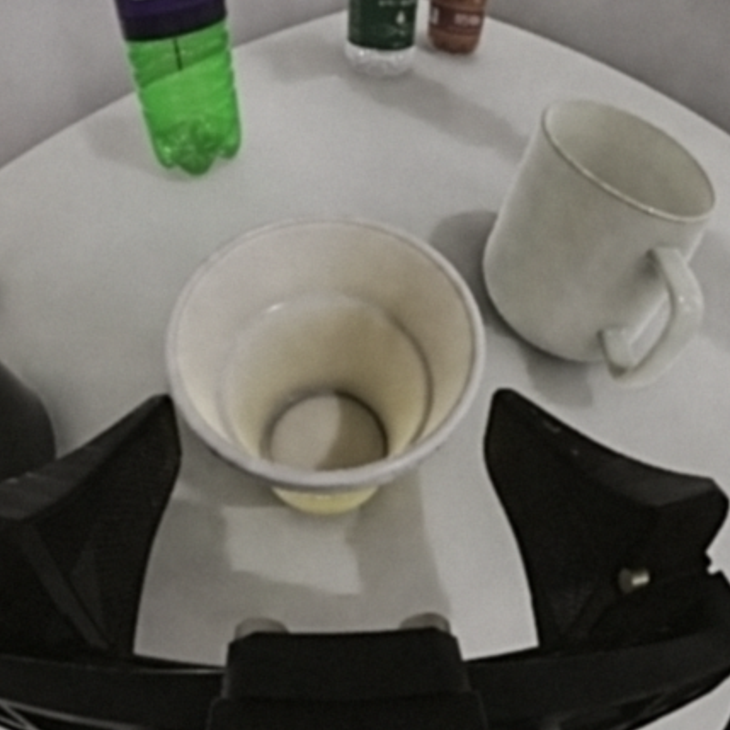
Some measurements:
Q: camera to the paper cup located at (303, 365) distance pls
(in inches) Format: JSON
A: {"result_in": 6.6}
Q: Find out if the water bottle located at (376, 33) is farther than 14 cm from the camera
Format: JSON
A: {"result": true}
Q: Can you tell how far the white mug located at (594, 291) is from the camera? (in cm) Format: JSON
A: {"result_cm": 16.6}
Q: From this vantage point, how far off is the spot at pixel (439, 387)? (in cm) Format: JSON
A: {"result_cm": 12.2}
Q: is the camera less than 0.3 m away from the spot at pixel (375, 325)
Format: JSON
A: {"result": true}
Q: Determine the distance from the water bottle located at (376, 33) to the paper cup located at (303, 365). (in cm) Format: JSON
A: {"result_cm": 29.8}
